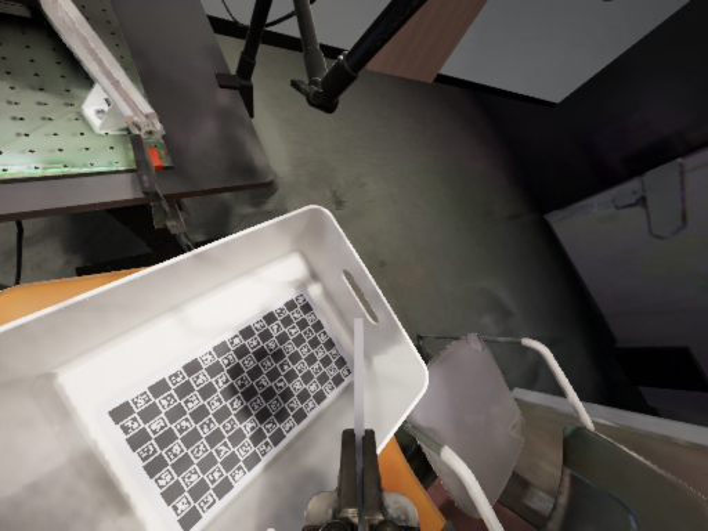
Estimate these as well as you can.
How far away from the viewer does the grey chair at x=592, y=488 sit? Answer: roughly 0.634 m
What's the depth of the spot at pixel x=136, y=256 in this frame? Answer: roughly 0.827 m
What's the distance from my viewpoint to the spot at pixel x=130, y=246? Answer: roughly 0.900 m
